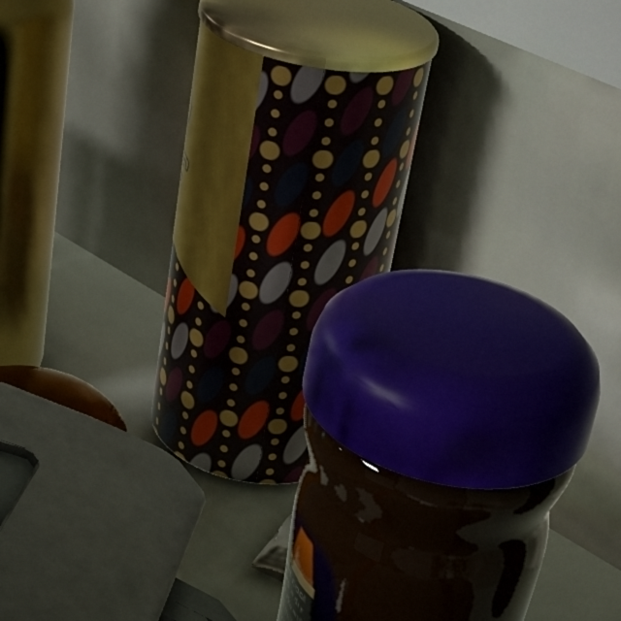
Looking at the spot at 151,168 and the spot at 607,283, the one further back is the spot at 151,168.
How much farther the spot at 120,137 is than the spot at 336,304 from the camera: 29.3 cm.
The estimated distance from the spot at 277,194 to the spot at 419,341 is 16.5 cm.
The distance from the camera to the spot at 419,341 is 34.4 cm.
